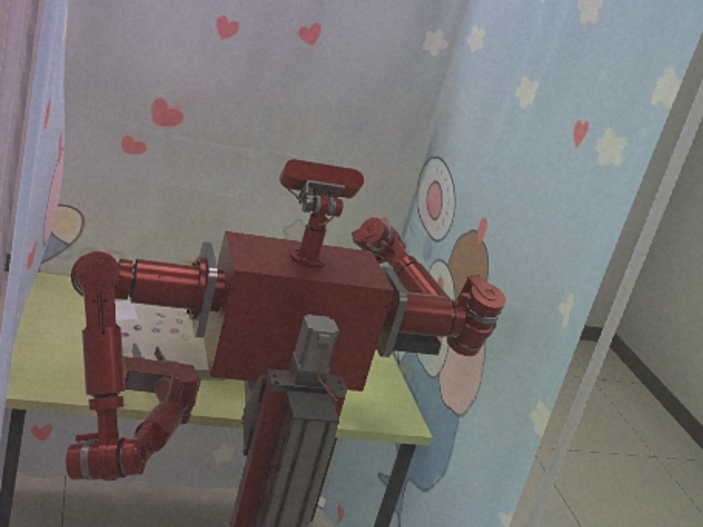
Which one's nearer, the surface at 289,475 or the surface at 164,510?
the surface at 289,475
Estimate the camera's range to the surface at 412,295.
about 185 cm
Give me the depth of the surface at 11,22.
about 124 cm
